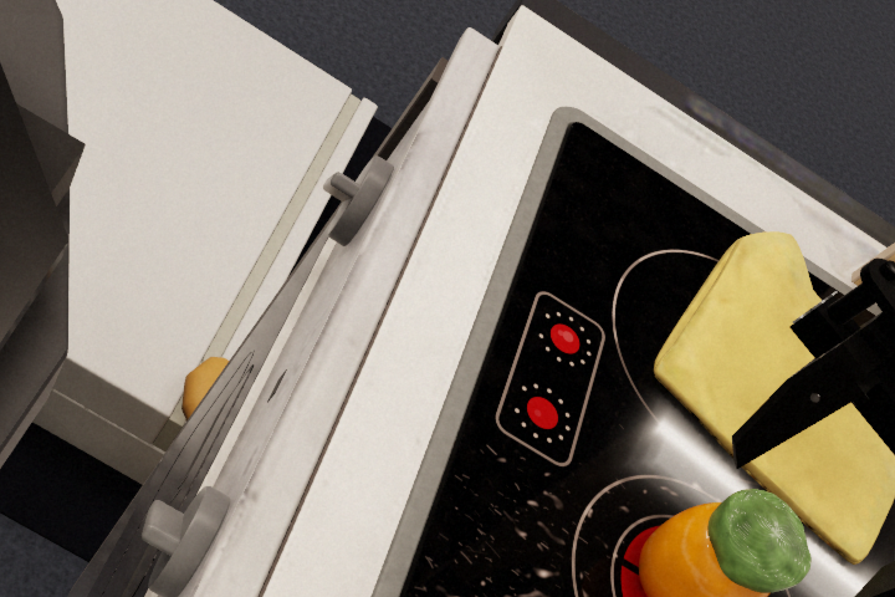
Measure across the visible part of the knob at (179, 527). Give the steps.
Actual size: about 3.6 cm
Edge pixels: (147, 585), (200, 490)
Apparent size = sqrt((200 - 147)^2 + (585 - 490)^2) = 109 px
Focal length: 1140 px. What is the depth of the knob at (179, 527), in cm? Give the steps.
Depth = focal length * actual size / apparent size = 1140 * 3.6 / 109 = 37.7 cm
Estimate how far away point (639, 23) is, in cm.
203.4
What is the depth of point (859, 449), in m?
0.457
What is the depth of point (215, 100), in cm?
132.8
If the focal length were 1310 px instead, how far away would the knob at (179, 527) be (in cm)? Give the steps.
Depth = focal length * actual size / apparent size = 1310 * 3.6 / 109 = 43.3 cm
